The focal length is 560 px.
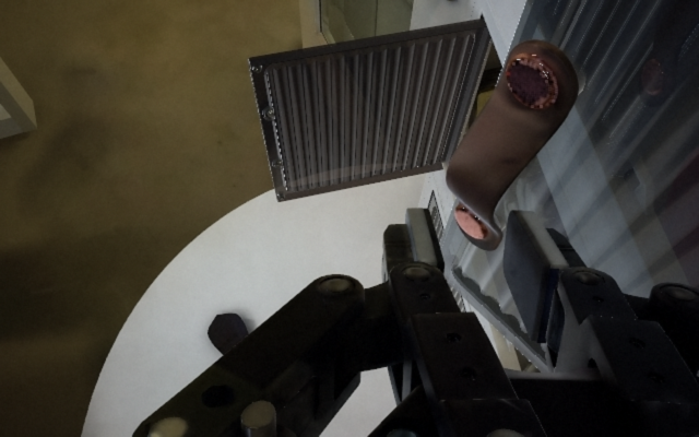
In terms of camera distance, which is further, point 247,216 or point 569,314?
point 247,216

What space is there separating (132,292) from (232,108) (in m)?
0.72

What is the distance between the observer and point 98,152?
1861mm

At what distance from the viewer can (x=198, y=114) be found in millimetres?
1943

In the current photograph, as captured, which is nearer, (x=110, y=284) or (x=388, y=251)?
(x=388, y=251)

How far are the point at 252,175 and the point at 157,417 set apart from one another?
177.6 centimetres

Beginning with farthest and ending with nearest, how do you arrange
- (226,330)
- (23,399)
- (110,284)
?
(110,284) > (23,399) > (226,330)

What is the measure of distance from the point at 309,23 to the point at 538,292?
181.3 cm

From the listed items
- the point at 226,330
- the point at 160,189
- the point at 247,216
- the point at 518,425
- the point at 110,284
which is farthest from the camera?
the point at 160,189

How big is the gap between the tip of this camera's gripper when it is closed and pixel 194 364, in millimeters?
731

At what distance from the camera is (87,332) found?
5.158ft

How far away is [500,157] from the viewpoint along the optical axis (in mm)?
155

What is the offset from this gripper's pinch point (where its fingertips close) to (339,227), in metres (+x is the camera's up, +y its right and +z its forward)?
(-0.008, -0.052, 0.760)

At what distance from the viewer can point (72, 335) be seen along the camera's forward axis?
156.7 cm

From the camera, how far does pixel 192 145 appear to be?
1.88m

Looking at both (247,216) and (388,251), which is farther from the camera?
(247,216)

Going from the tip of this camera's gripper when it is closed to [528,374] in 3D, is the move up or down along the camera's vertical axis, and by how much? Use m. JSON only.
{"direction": "down", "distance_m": 0.020}

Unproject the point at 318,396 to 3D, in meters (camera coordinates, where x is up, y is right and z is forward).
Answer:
(-0.034, -0.006, 0.108)

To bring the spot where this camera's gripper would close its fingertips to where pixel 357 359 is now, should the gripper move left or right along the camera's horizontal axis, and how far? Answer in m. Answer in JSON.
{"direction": "left", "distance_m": 0.033}

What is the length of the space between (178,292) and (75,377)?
858 mm

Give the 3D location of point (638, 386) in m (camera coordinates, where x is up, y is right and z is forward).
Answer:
(-0.026, 0.044, 0.085)

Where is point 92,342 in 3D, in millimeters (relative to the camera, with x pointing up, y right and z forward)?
(-347, -719, 1559)

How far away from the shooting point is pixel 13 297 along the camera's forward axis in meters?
1.62

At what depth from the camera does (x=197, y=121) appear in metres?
1.93

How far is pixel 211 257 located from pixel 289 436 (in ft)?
2.76

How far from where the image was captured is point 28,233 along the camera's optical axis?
5.630 ft

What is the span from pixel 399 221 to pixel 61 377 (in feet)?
3.69
